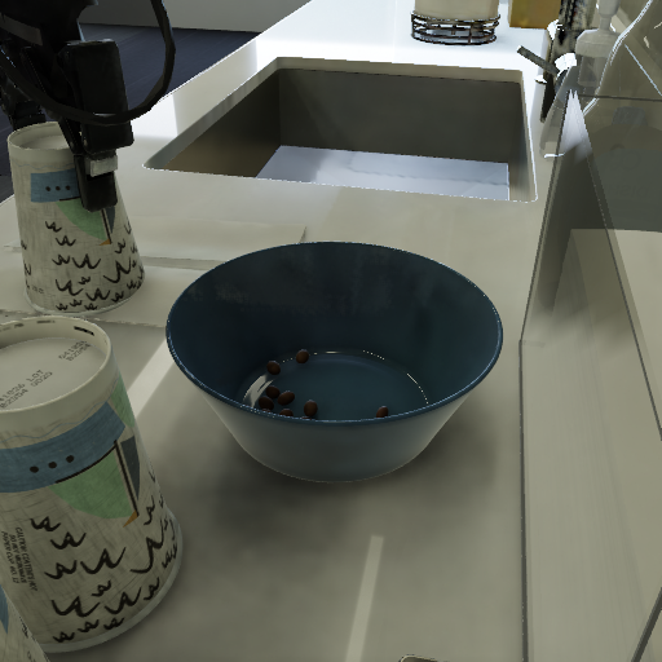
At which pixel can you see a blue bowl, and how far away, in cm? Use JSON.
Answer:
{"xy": [423, 339], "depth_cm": 42.1}

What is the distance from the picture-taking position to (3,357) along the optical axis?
267 millimetres

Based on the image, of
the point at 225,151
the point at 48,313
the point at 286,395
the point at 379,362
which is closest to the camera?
the point at 286,395

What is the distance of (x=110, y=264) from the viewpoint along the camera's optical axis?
47.6 centimetres

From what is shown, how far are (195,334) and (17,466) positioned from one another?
0.16m

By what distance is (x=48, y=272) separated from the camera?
46.7 centimetres

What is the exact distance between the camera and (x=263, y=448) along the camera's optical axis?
0.34 metres

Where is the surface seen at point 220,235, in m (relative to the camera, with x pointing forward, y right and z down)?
(0.591, -0.095, -0.081)

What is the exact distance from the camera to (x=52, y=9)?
0.38 m

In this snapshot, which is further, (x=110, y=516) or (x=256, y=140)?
(x=256, y=140)

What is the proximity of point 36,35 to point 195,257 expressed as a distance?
0.20m

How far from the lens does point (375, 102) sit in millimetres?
1203

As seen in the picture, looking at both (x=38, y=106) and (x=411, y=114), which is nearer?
(x=38, y=106)

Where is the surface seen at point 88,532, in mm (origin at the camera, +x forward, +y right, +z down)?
(258, -91, 75)

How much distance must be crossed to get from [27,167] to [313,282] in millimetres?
193

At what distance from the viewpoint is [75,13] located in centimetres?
39.3

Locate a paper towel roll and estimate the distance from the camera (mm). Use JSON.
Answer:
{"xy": [445, 16], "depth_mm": 1255}

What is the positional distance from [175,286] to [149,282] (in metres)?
0.02

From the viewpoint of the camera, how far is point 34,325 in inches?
10.78
